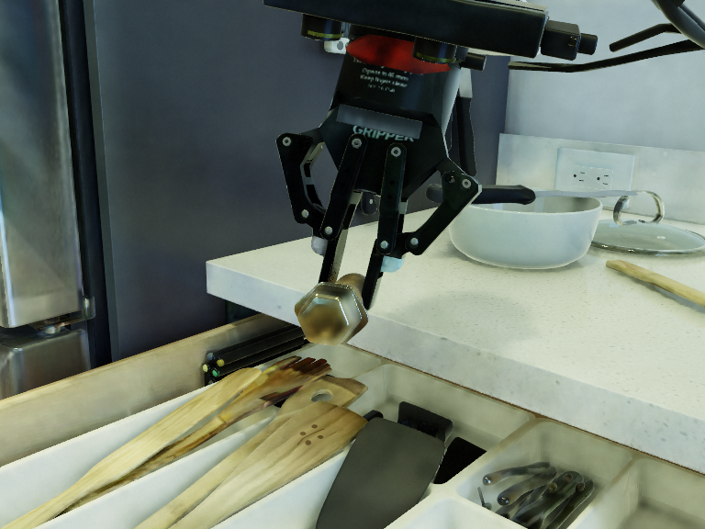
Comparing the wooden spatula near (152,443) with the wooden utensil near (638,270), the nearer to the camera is the wooden spatula.
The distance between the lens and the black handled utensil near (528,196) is 78.3 centimeters.
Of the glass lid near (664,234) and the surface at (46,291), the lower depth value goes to the surface at (46,291).
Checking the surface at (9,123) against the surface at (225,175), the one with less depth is the surface at (9,123).
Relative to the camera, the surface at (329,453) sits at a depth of 59.6 centimeters.
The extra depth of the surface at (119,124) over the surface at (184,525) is 12.5 centimeters.
